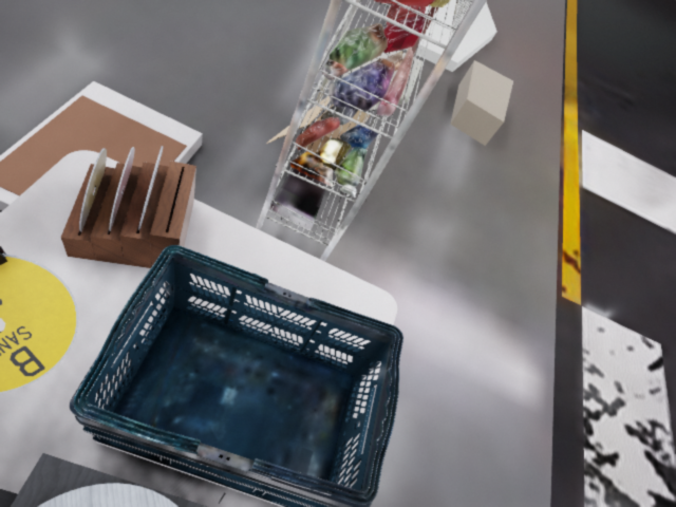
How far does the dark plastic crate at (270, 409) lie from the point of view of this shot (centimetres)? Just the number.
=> 60.8
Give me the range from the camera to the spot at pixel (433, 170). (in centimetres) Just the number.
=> 215.4
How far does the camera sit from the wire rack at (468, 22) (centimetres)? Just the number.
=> 86.7
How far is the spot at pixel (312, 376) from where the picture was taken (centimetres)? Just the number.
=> 65.0
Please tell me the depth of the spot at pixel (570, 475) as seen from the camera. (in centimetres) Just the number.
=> 152.8
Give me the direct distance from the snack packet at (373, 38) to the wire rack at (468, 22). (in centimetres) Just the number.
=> 44.3
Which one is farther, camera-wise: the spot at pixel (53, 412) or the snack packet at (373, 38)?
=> snack packet at (373, 38)
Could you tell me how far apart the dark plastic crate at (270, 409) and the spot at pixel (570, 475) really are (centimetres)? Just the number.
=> 139.1
